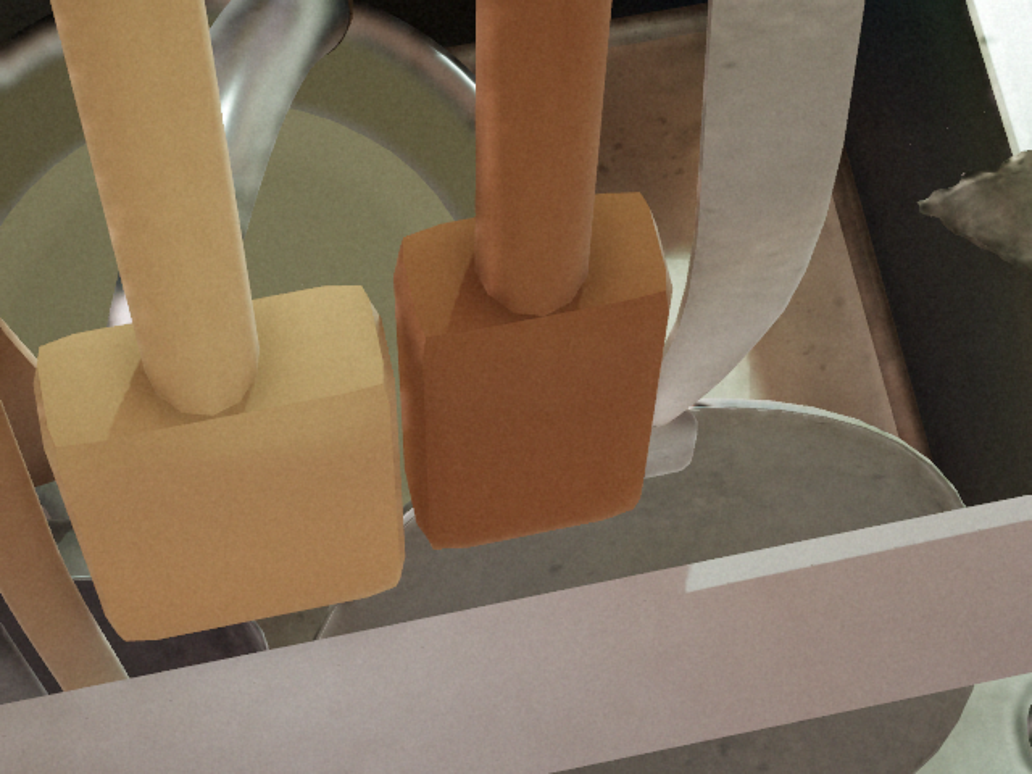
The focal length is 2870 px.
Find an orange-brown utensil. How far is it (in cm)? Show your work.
Pixel: (545, 371)
Endpoints: (393, 278), (665, 262)
Size in pixels = √((665 − 393)² + (278 − 262)²) = 272 px
Physical size ≈ 3.8 cm
Distance = focal length × physical size ÷ size in pixels = 2870 × 3.8 ÷ 272 = 40.1 cm
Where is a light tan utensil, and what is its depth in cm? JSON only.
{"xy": [228, 415], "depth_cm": 39.2}
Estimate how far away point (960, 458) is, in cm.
107.6
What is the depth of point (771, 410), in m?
0.599
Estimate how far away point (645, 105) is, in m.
1.183
